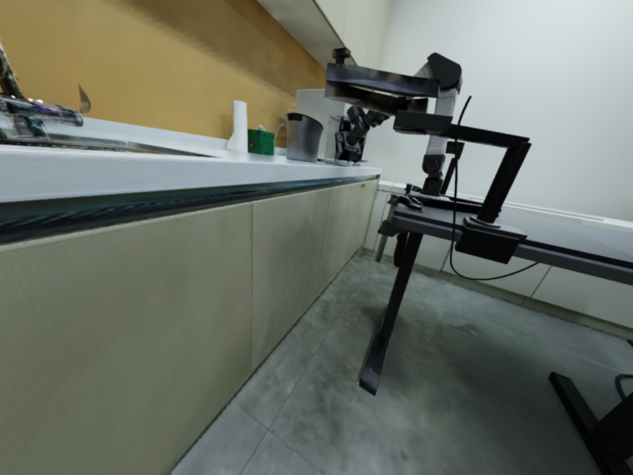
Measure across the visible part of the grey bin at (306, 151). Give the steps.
Physical span ≈ 14.7 cm
Edge pixels: (286, 136), (319, 140)
Span in pixels = √((319 − 286)² + (140 − 136)²) = 33 px
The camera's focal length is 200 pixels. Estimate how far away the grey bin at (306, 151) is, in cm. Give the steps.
Distance from the camera = focal length × physical span ÷ span in pixels = 200 × 14.7 ÷ 33 = 89.1 cm
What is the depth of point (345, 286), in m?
1.520
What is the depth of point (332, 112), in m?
1.134
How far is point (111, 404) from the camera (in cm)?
32.8
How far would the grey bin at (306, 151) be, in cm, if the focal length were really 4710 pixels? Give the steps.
Distance from the camera = focal length × physical span ÷ span in pixels = 4710 × 14.7 ÷ 33 = 2098.1 cm
